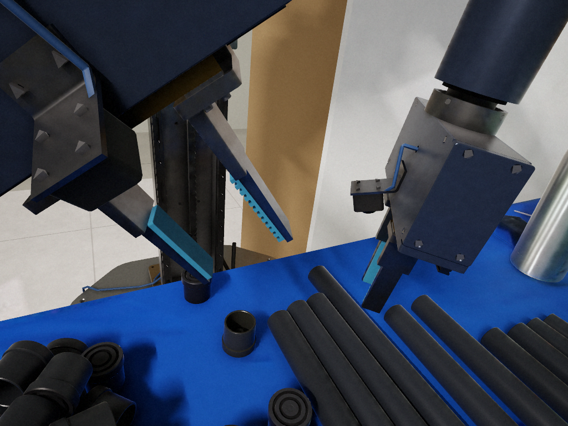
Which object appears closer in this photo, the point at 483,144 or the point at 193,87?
the point at 193,87

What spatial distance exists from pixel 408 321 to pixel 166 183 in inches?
20.90

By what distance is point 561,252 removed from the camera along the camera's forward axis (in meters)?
0.453

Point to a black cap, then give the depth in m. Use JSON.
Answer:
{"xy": [242, 333], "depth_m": 0.309}

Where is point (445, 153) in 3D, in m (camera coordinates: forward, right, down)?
(0.189, 0.088, -0.033)

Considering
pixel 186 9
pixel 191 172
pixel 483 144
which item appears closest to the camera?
pixel 186 9

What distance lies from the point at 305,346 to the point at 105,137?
265mm

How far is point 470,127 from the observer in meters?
0.225

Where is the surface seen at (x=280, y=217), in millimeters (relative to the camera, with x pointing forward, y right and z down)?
(178, -2, 2)

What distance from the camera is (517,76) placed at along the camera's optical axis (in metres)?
0.206

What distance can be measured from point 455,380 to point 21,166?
34.0 cm

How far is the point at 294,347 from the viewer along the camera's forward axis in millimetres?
310

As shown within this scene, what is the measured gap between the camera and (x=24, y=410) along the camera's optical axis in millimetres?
205

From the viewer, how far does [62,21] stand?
103 millimetres

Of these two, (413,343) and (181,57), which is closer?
(181,57)

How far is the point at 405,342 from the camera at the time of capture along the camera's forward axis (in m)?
0.346

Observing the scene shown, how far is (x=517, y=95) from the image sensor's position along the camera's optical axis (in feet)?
0.703

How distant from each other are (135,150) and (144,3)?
0.044 meters

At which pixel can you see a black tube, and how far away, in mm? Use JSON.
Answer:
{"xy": [530, 414], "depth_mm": 281}
